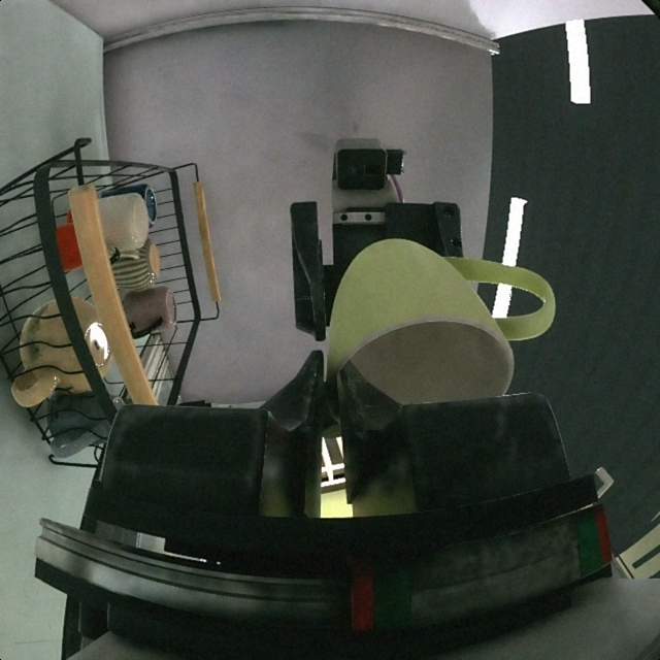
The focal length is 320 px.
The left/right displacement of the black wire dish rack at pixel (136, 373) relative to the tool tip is 0.14 meters left.
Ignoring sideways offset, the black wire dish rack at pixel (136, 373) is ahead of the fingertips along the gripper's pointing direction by 0.02 meters.
